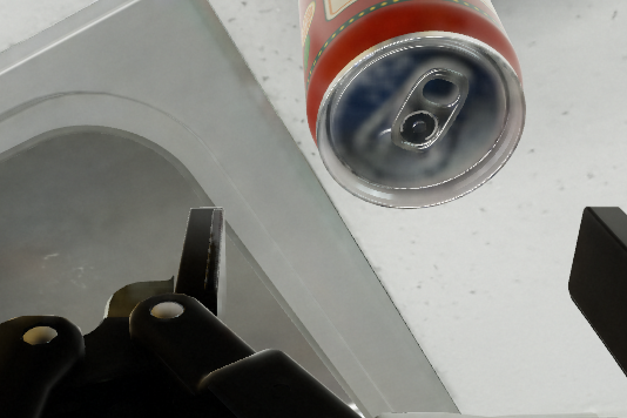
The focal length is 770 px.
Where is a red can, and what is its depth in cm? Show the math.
Pixel: (415, 73)
Opposite edges: (305, 104), (525, 104)
Span in the image = 525 - 305 = 220 px
Physical span ≈ 5.6 cm
Distance from the camera = focal length · physical span / span in the image = 770 · 5.6 / 220 = 19.6 cm
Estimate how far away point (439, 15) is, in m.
0.187
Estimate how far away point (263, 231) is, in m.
0.369
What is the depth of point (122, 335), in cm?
12.2
